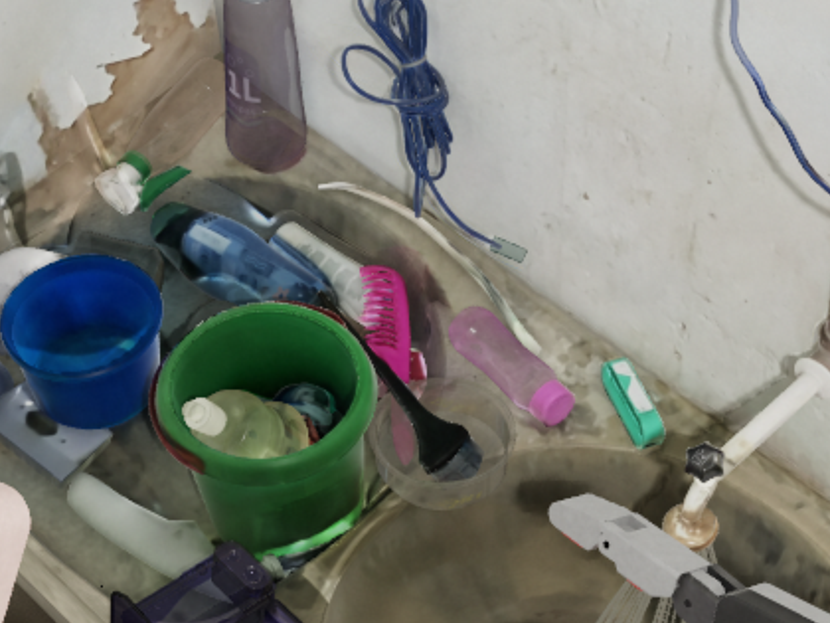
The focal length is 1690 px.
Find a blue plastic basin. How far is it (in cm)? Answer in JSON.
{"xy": [78, 372], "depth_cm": 176.6}
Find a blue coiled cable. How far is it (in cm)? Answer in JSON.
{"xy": [417, 36], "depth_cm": 158.3}
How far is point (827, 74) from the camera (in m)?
1.246
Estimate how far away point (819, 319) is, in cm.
143.3
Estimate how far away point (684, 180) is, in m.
1.455
